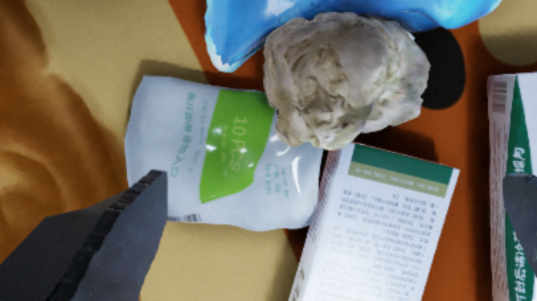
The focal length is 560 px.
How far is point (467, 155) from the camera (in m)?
0.25
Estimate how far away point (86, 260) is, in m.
0.08
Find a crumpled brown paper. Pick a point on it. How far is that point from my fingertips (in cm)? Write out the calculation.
Where the fingertips would meet: at (334, 177), depth ≈ 13.8 cm
Crumpled brown paper: at (324, 78), depth ≈ 19.4 cm
Ahead = object depth − fingertip depth = 19.4 − 13.8 = 5.6 cm
Right of the fingertips ≈ 0.0 cm
Down from the fingertips ≈ -3.7 cm
Straight-line distance = √(ahead² + right² + down²) = √(5.6² + 0.0² + (-3.7)²) = 6.7 cm
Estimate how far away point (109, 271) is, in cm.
9.1
